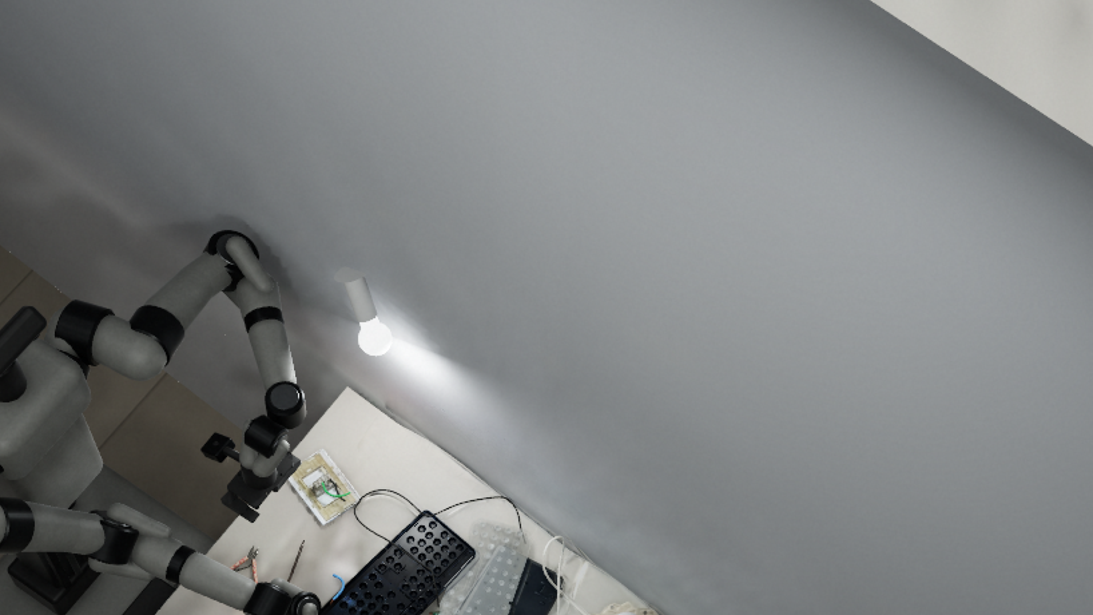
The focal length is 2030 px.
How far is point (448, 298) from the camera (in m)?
3.139
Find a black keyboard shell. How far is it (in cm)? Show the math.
Location: (373, 596)
Edge pixels: (370, 560), (422, 612)
Apparent span = √((422 - 370)² + (612 - 560)²) = 74 px
True span ≈ 13.5 cm
Depth = focal length × true span / apparent span = 2030 × 13.5 / 74 = 370.3 cm
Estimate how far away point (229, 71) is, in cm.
302.4
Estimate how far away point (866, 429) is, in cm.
256.8
